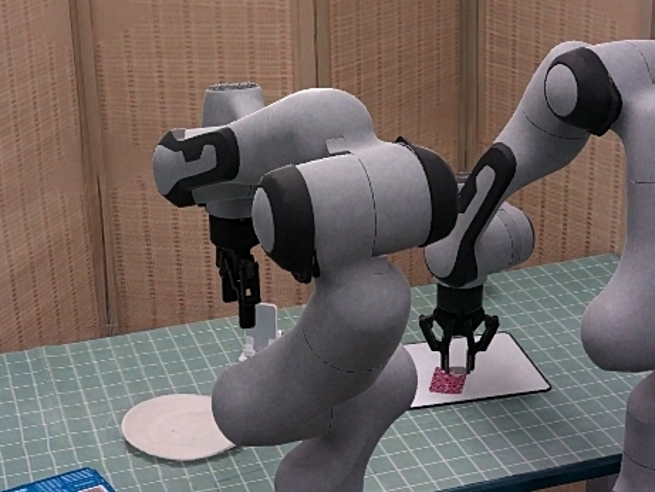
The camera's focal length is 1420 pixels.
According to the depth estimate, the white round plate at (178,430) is 7.5 feet from the camera.
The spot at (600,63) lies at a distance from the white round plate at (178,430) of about 3.0 feet.
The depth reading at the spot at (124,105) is 9.2 feet.
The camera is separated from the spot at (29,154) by 8.8 feet.
